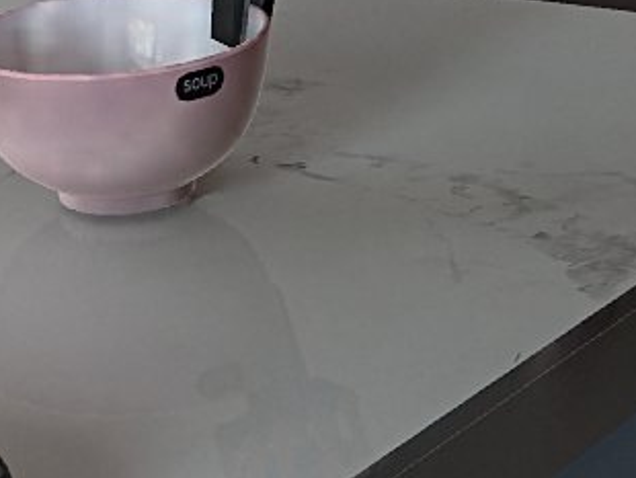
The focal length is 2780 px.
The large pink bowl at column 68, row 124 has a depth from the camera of 1.3 meters.
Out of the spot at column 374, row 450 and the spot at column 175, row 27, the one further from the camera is the spot at column 175, row 27.
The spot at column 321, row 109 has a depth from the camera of 1.5 meters.
